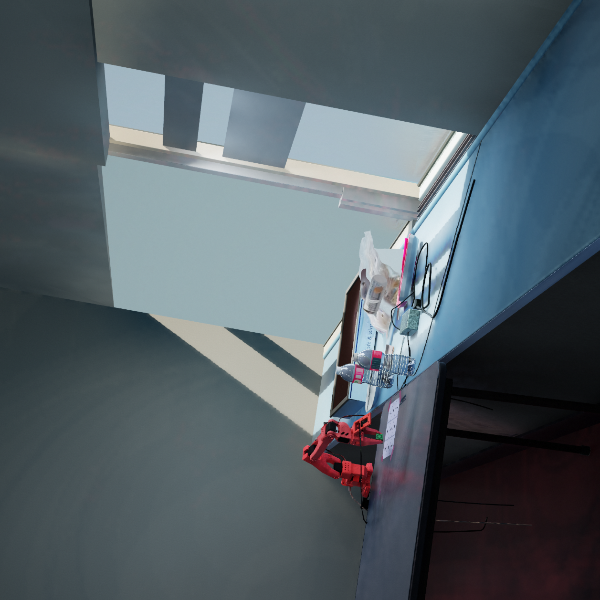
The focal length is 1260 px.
Q: Determine whether the white paper at <391, 435> is located at a distance greater than 5 meters from the camera. Yes or no?
A: no
Q: what's the real distance the clear water bottle at <373, 357> to the pink pencil case at <413, 248>
A: 0.47 meters
Q: Please tell me the depth of the silver can at <379, 291> as seen from the camera.
A: 4.57 meters
Q: Are the camera and the speckled power adapter at <405, 327> separated by more than 5.6 meters? Yes or no?
A: no
Q: Is the pink pencil case at <413, 248> less than 3.3 meters out from the lens? Yes or no?
A: no
Q: Pixel <175, 164> — depth?
A: 4.42 meters
Q: Estimate the distance that separates pixel <567, 145> and the speckled power adapter at <405, 327>.
A: 1.47 meters
Q: Work out how far the clear water bottle at <373, 357> is from the camera's viewpoint.
A: 4.00 meters
